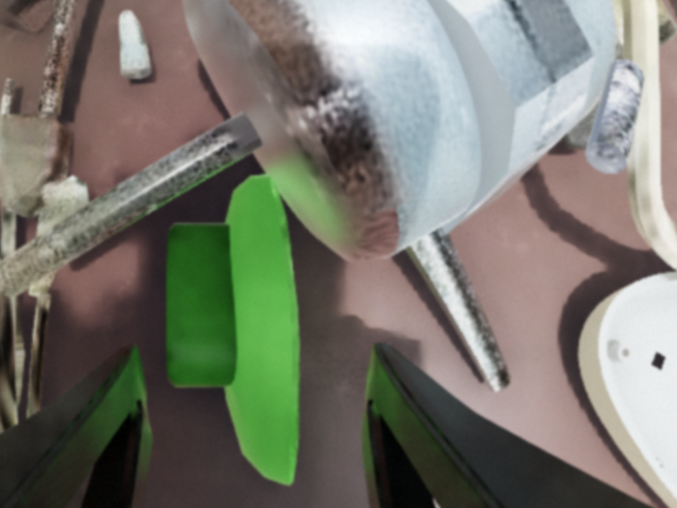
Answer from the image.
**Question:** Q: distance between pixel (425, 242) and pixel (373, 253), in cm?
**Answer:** About 2.6 cm

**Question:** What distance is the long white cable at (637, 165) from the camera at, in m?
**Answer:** About 0.090 m

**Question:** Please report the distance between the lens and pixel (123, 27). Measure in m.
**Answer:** About 0.135 m

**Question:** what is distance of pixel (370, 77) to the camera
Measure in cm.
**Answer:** About 6.4 cm

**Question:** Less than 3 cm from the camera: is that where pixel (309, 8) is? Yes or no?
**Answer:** No

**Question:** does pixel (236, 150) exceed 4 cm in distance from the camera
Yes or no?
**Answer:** Yes

